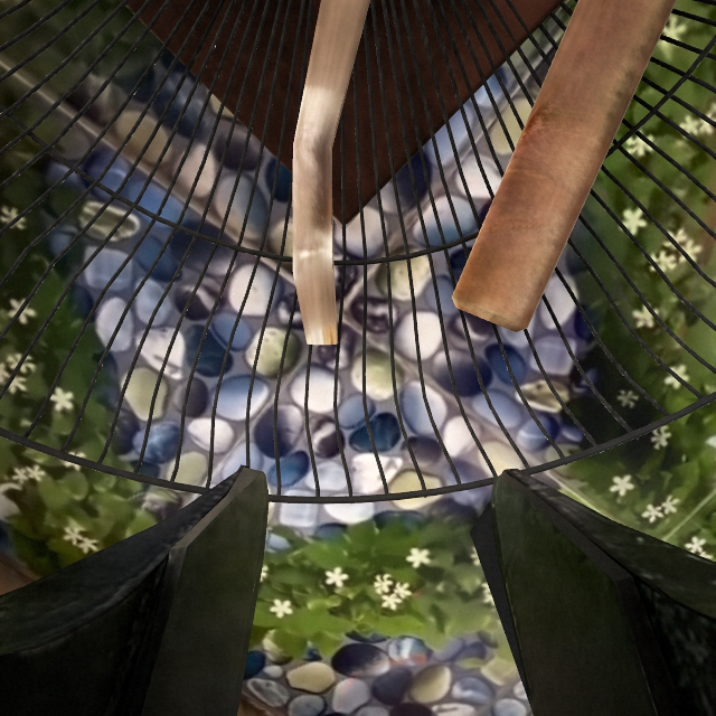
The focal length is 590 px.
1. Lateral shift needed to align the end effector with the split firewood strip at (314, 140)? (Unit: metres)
Left 0.019m.
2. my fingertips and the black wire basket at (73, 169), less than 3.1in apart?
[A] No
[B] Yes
A
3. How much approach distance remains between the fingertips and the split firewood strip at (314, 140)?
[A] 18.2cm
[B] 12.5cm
B
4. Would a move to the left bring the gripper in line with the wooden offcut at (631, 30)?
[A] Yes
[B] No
B
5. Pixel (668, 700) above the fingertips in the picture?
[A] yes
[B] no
B
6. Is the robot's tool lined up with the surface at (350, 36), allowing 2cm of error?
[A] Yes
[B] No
B
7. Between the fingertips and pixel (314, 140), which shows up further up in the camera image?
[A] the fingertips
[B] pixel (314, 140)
B
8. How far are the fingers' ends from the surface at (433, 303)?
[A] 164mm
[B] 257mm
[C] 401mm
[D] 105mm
C
